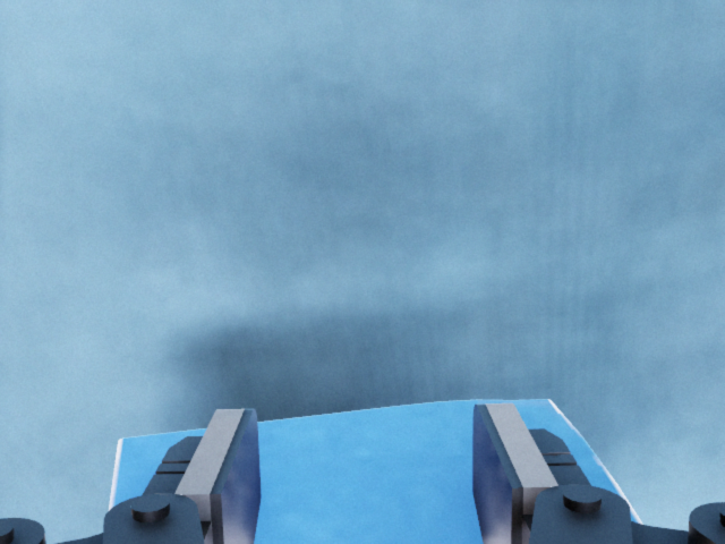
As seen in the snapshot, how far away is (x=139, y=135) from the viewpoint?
0.624ft

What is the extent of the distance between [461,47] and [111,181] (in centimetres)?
8.4

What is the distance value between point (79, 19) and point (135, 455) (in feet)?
0.293

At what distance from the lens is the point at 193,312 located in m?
0.211

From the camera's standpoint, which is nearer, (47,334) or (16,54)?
(16,54)

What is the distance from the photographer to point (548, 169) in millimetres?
210

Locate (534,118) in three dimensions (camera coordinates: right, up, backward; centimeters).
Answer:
(4.0, 3.6, -20.3)

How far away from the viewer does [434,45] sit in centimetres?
19.2

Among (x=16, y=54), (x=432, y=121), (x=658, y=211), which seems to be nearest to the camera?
(x=16, y=54)

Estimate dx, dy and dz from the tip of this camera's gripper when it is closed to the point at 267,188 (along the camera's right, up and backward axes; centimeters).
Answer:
(-2.2, 5.4, -4.6)

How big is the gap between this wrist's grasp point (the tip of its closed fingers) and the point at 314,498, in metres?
0.014

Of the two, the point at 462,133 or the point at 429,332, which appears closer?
the point at 462,133

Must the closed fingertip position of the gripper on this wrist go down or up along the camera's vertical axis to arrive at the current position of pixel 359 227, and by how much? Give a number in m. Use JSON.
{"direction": "up", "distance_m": 0.046}

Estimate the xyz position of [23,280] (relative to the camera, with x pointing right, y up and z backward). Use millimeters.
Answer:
(-78, -2, -200)

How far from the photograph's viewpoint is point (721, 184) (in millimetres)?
219

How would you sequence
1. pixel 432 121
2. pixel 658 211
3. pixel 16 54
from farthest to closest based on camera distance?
pixel 658 211 → pixel 432 121 → pixel 16 54

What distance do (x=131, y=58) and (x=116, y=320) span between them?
0.063 m

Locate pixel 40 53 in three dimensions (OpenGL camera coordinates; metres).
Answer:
(-0.067, 0.045, -0.179)

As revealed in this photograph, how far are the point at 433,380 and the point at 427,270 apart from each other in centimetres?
3.3

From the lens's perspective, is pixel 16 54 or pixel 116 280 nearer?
pixel 16 54

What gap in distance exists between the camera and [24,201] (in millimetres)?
192

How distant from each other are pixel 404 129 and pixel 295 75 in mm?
28

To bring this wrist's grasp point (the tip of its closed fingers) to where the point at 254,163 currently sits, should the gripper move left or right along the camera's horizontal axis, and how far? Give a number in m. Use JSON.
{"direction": "left", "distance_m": 0.025}

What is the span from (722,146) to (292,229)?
10.8cm

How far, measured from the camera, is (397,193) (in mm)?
206

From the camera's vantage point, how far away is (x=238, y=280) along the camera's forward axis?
209 millimetres

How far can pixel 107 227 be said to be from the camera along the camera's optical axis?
198 millimetres
